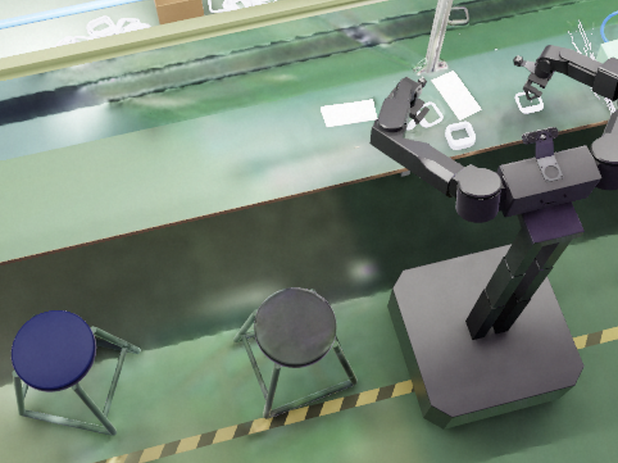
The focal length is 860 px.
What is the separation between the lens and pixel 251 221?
3739mm

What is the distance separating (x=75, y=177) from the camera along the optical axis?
9.640 ft

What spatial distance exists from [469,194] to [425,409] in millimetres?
1216

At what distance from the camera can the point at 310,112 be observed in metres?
3.066

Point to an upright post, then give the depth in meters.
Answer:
[439,26], 2.907 meters

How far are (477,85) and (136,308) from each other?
163.9cm

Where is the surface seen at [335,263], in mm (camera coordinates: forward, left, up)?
(3661, -112, -137)

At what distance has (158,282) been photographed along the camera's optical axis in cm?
360.9

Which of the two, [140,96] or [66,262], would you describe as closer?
[140,96]

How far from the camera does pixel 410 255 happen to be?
3683 mm

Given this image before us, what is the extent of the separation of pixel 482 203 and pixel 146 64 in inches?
56.23

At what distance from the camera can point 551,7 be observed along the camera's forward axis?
3286 millimetres

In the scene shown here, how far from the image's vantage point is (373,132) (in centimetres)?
261.5

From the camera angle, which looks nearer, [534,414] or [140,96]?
[140,96]

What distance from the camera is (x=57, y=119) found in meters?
3.040

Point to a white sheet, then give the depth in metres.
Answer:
[340, 117], 3.055 metres

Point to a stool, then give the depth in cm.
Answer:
(292, 319), 306.6 cm

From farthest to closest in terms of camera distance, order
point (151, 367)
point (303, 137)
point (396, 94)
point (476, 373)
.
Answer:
1. point (151, 367)
2. point (476, 373)
3. point (303, 137)
4. point (396, 94)

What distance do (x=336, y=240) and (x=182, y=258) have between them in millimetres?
668

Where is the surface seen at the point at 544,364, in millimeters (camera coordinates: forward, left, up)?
(3242, -888, -504)
